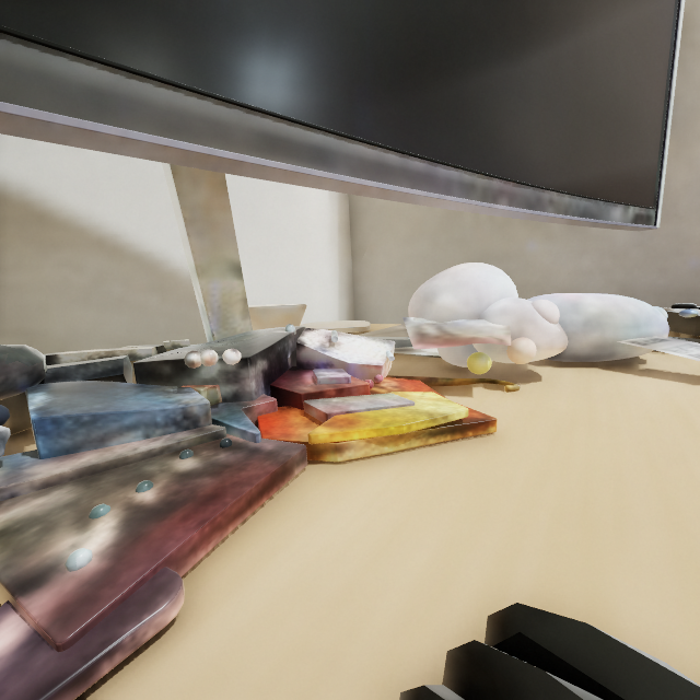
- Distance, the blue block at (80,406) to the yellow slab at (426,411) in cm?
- 9.4 cm
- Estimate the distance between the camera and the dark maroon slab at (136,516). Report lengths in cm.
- 5.9 cm
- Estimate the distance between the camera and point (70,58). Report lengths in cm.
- 7.7 cm
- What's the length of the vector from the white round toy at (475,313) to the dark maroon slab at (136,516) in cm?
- 14.5 cm
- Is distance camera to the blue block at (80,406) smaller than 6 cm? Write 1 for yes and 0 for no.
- 0
